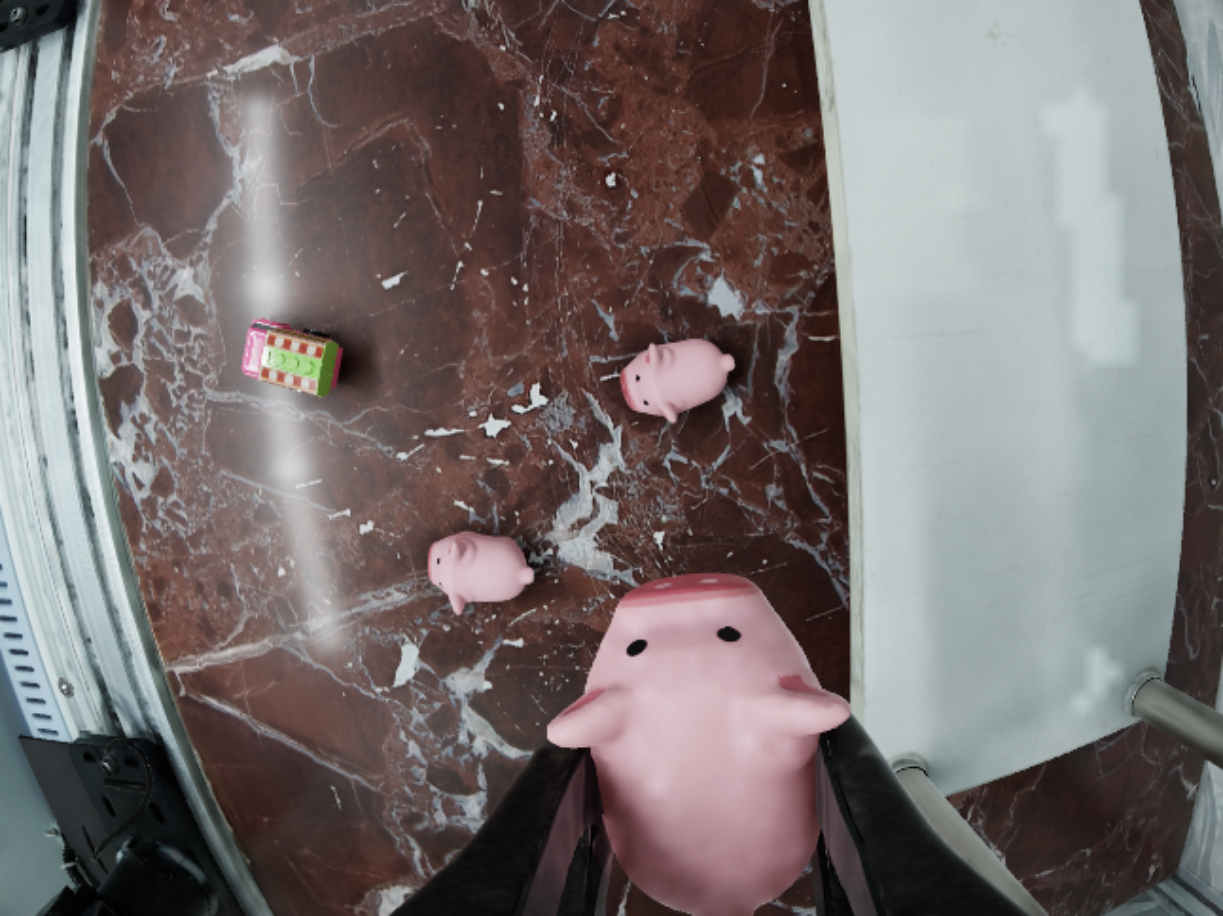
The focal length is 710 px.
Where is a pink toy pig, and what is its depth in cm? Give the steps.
Position in the image: (663, 368)
Edges: (628, 403), (719, 348)
Size in the image = sqrt((719 - 628)**2 + (403 - 348)**2) = 106 px
Actual size ~ 4.7 cm
Distance from the camera = focal length * actual size / size in the image = 710 * 4.7 / 106 = 31.5 cm
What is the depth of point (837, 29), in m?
0.274
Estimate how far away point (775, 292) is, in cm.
34.0
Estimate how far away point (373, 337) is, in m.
0.306
